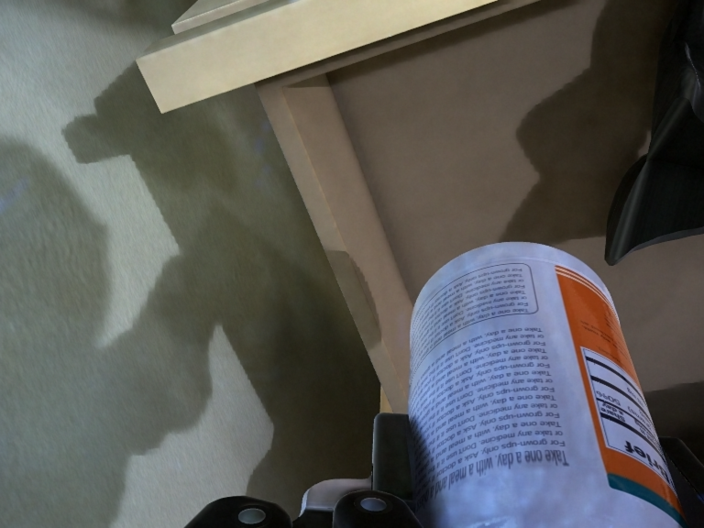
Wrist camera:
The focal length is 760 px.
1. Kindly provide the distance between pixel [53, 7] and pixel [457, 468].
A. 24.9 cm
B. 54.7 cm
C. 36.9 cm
C
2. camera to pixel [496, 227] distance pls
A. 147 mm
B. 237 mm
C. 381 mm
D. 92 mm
C
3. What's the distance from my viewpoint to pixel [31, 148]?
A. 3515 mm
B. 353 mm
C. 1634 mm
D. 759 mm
B
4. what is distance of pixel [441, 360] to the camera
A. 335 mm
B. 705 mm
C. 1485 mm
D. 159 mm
D
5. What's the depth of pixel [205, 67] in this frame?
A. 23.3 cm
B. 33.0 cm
A
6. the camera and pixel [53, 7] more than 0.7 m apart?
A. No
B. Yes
A
